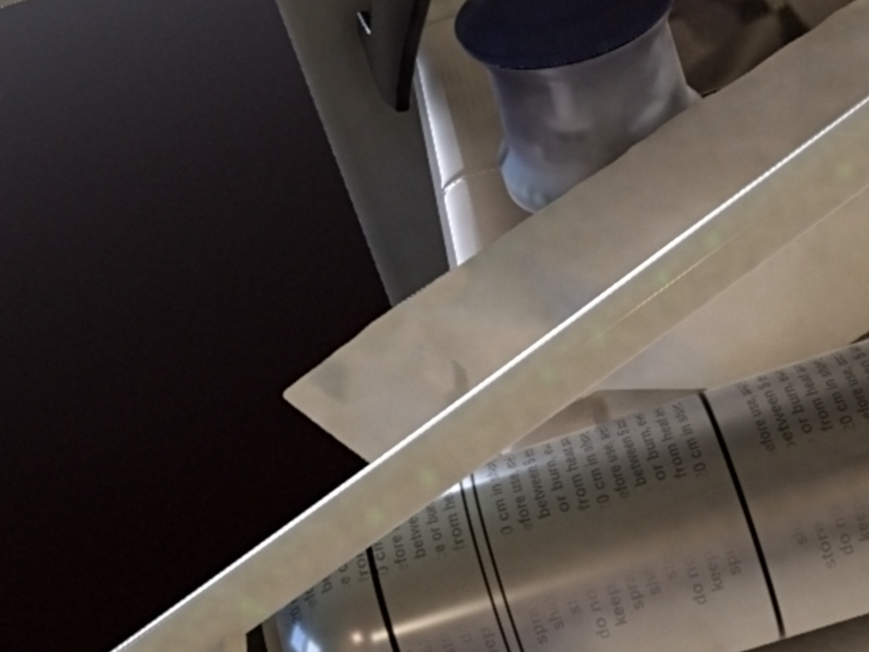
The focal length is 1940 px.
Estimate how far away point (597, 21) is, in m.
0.512
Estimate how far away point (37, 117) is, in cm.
132.5
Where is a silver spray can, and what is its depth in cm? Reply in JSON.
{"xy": [649, 562], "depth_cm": 37.9}
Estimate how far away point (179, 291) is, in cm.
106.9
